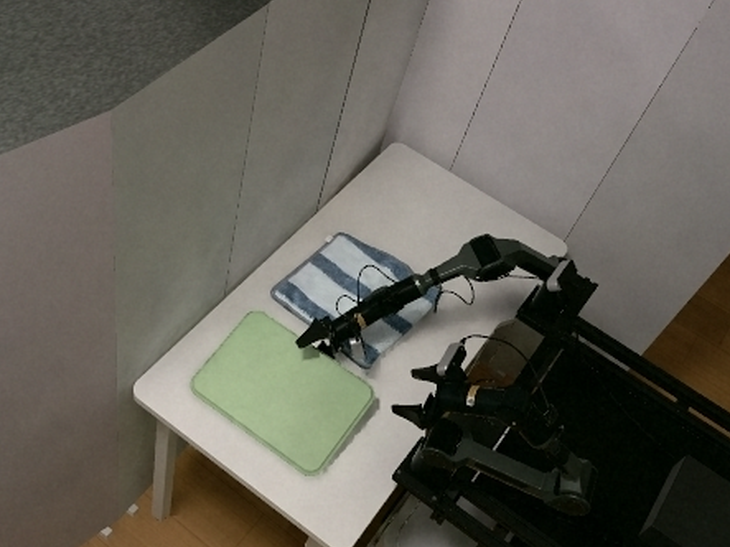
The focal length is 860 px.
How far off is the green tray at <267, 368> from whoever took this picture?
[A] 0.94 m [B] 4.18 m [C] 1.99 m [D] 0.45 m
C
The spot at pixel <205, 330> — depth?
[A] 2.07 m [B] 1.32 m [C] 0.83 m [D] 0.53 m
A
Does the spot at pixel <246, 498> sit beyond the 5 m mark from the camera?
[A] Yes [B] No
B
distance from camera to the spot at pixel <627, 56>?
[A] 1.36 m [B] 2.13 m [C] 5.30 m [D] 3.36 m
B
